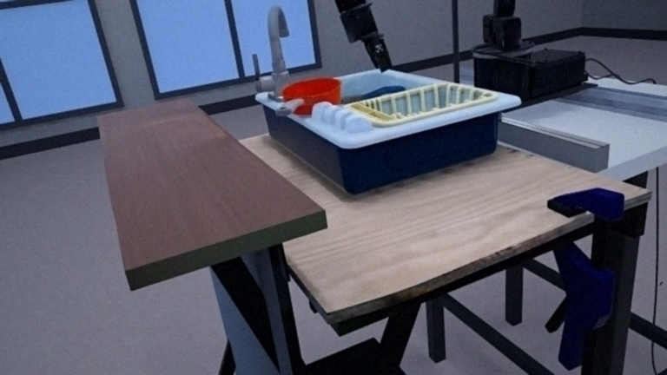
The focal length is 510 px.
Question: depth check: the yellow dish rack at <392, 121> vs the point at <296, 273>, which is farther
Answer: yellow dish rack at <392, 121>

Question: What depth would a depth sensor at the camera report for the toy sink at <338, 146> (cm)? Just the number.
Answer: 62.2

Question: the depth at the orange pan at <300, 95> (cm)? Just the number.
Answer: 79.5

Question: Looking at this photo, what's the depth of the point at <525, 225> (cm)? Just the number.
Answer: 53.4

